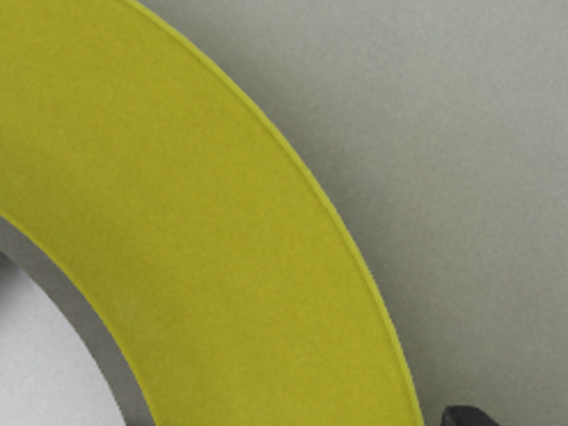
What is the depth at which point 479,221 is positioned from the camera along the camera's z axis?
0.545ft

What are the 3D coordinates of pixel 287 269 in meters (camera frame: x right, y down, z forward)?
(0.000, 0.005, 0.116)

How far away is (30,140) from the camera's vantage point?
11.5 cm

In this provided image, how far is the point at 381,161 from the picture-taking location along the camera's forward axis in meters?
0.165

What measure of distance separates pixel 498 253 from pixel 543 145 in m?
0.015

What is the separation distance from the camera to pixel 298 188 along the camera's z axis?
0.383 feet

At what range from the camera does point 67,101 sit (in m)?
0.115

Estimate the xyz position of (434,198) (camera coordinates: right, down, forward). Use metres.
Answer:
(0.019, -0.002, 0.166)

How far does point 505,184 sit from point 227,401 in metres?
0.064

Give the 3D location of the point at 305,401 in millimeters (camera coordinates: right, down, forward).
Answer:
(2, 17, 116)

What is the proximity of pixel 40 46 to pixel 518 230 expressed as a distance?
7.5 centimetres

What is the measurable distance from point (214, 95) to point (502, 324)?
6.5 centimetres

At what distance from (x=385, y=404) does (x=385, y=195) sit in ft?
0.172

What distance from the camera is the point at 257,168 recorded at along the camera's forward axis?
0.116 meters

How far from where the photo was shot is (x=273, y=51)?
0.165 metres

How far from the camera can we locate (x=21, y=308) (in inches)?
6.33

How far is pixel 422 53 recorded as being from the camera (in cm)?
16.6
